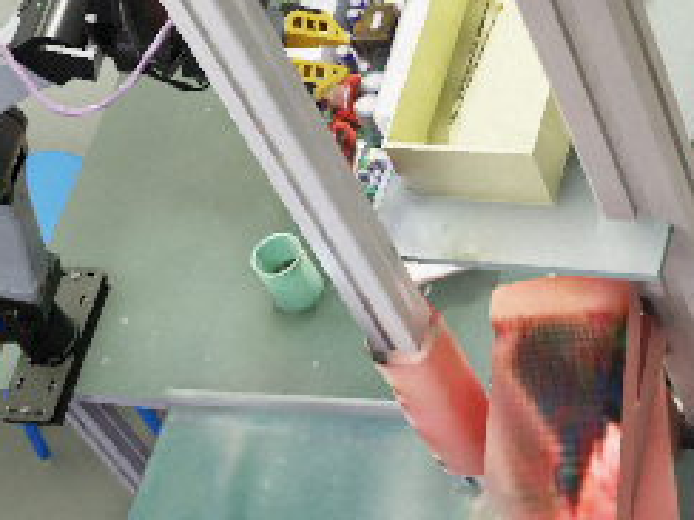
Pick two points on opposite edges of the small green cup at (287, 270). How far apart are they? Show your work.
True span ≈ 8.6 cm
Opposite edges: (266, 238), (309, 304)
Span in the image = √((309 - 266)² + (304 - 238)²) = 79 px
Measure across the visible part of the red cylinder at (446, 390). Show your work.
True span ≈ 7.7 cm
Opposite edges: (406, 416), (474, 374)
Span in the image = √((474 - 406)² + (416 - 374)²) = 80 px
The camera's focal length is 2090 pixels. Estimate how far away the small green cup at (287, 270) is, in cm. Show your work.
Depth = focal length × true span / span in the image = 2090 × 8.6 / 79 = 227.5 cm
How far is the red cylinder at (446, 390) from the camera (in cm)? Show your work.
Depth = focal length × true span / span in the image = 2090 × 7.7 / 80 = 201.2 cm
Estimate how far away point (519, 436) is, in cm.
178.4
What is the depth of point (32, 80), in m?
1.847
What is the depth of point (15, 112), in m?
2.030
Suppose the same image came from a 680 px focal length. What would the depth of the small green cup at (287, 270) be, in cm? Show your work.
Depth = focal length × true span / span in the image = 680 × 8.6 / 79 = 74.0 cm
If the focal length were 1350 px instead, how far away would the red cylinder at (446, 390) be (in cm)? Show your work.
Depth = focal length × true span / span in the image = 1350 × 7.7 / 80 = 129.9 cm
